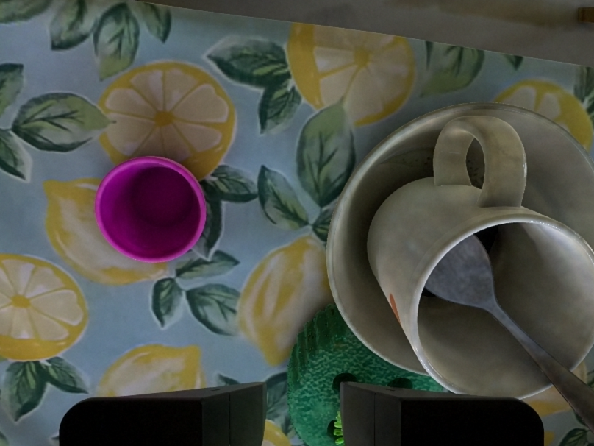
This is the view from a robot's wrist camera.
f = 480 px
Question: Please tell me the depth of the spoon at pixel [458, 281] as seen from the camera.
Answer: Approx. 25.6 cm

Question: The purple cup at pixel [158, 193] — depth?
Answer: Approx. 29.1 cm

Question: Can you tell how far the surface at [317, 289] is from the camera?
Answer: Approx. 31.6 cm

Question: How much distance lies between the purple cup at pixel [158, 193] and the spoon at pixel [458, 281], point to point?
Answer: Approx. 17.8 cm

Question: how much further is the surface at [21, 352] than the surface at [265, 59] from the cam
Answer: Approx. 4.7 cm

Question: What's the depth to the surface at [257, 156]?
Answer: Approx. 29.1 cm

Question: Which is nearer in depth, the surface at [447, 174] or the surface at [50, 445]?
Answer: The surface at [447, 174]

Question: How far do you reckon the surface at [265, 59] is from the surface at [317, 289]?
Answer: Approx. 14.6 cm

